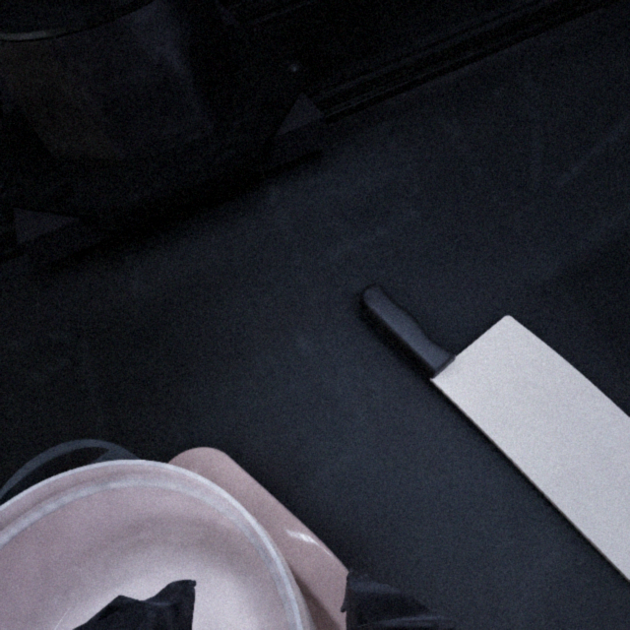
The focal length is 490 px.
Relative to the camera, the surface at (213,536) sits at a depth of one hundred eighty-three millimetres.
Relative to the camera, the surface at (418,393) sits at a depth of two hundred thirteen millimetres.
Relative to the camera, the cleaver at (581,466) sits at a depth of one hundred eighty-two millimetres.
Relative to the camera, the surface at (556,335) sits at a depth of two hundred nineteen millimetres.
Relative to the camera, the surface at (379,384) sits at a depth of two hundred eighteen millimetres.
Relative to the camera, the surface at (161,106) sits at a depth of two hundred sixty-seven millimetres.
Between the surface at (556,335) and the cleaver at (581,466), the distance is sixty millimetres.
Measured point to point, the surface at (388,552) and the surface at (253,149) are two hundred ten millimetres apart.
